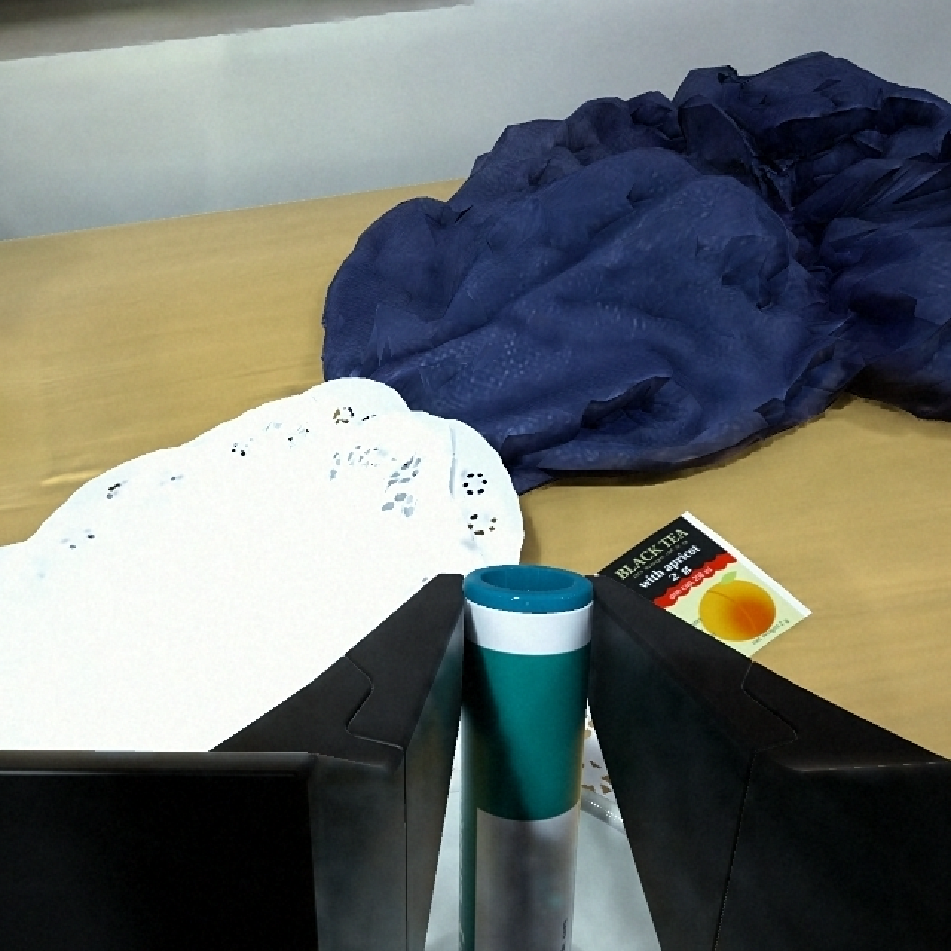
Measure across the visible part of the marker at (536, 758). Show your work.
True span ≈ 1.8 cm
Edge pixels: (460, 757), (583, 759)
Span in the image = sqrt((583 - 460)^2 + (759 - 757)^2) = 123 px
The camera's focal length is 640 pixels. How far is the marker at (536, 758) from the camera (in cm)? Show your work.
Distance = focal length * true span / span in the image = 640 * 1.8 / 123 = 9.4 cm
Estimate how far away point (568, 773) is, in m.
0.089
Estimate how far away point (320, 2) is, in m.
0.546
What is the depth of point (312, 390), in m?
0.326
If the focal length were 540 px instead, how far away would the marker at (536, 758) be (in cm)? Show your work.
Distance = focal length * true span / span in the image = 540 * 1.8 / 123 = 7.9 cm
